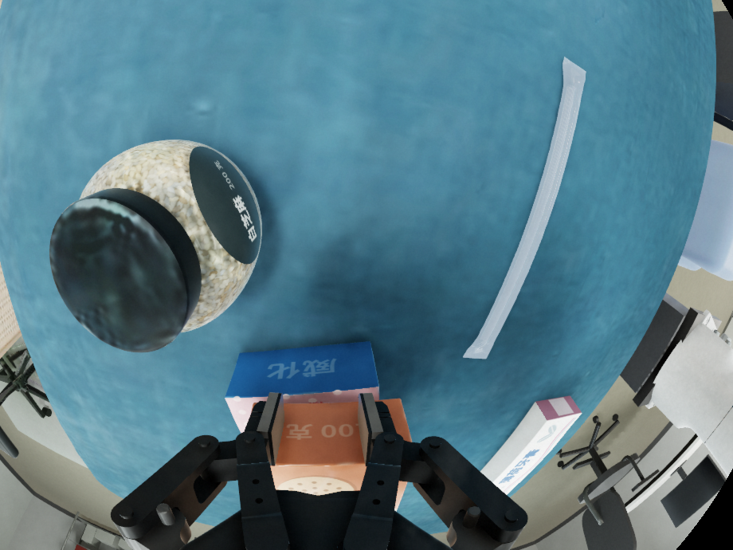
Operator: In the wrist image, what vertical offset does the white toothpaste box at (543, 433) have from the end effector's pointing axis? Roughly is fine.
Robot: 12 centimetres down.
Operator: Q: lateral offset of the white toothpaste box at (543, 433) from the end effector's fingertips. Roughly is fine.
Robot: 23 centimetres to the right.
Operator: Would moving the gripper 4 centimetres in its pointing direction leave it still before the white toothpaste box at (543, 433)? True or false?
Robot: True.
